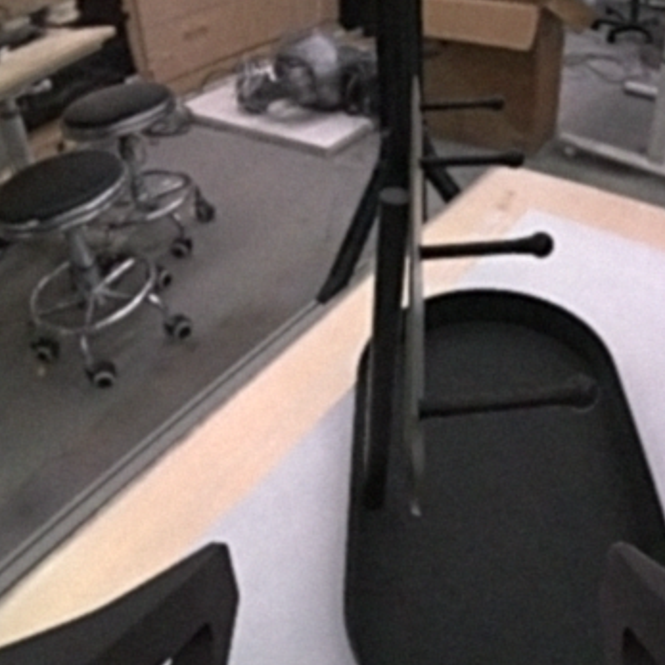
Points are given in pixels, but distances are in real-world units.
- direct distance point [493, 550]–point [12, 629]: 27.8 cm
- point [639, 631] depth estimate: 7.7 cm
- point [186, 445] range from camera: 41.2 cm
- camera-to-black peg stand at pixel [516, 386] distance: 38.3 cm
